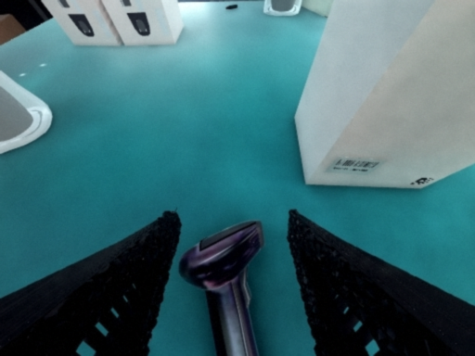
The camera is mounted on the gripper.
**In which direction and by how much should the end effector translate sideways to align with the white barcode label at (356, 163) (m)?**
Right: 0.14 m

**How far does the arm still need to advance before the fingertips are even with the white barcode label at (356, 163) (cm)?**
10 cm

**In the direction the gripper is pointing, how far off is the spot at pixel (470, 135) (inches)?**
3 in

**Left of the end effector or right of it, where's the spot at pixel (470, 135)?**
Right

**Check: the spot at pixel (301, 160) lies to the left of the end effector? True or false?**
False

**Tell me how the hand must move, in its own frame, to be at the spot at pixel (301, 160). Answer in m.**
Right: 0.11 m / down: 0.03 m / forward: 0.17 m

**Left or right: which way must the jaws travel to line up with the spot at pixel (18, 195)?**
Left

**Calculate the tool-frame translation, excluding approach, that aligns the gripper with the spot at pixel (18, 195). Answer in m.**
Left: 0.34 m / down: 0.07 m

